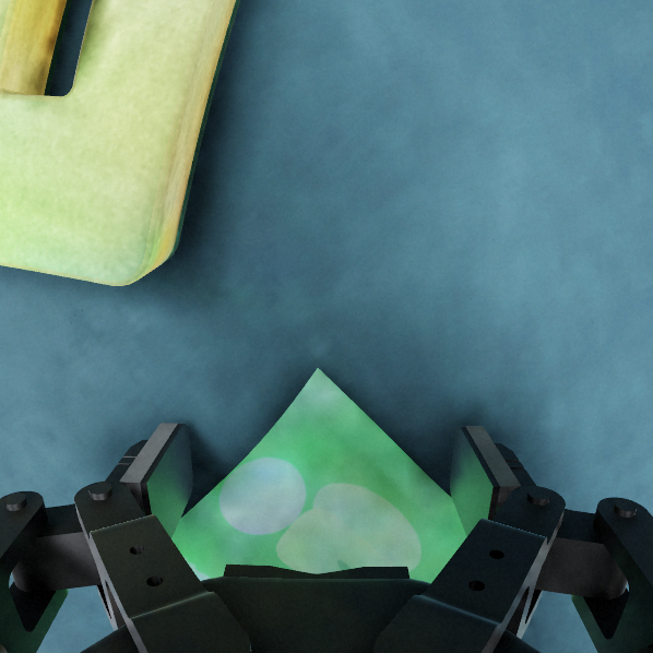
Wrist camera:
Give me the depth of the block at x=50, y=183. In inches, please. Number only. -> 4.0
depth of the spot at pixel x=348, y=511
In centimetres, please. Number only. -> 14.6
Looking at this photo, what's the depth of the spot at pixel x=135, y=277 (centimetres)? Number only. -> 10.7
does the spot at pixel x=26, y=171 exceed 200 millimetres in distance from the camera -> No.
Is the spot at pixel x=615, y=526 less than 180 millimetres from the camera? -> Yes.
